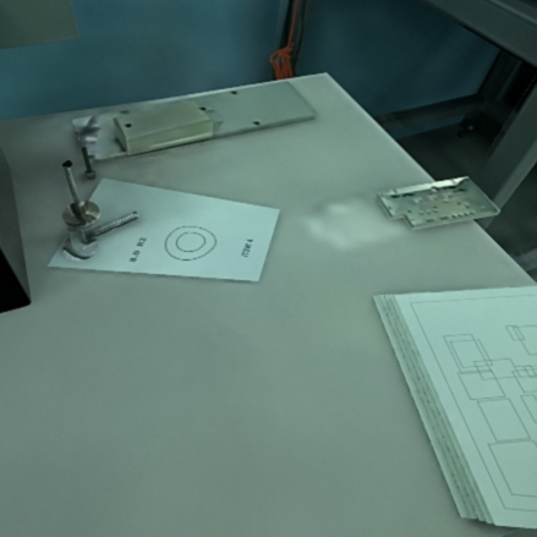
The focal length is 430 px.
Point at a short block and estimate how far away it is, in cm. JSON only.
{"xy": [192, 118], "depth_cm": 52.0}
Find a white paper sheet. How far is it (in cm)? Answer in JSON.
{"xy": [229, 234], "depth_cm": 44.5}
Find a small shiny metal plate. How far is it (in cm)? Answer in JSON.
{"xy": [454, 191], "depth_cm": 49.5}
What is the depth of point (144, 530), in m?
0.283
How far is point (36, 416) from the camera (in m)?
0.326
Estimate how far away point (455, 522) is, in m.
0.293
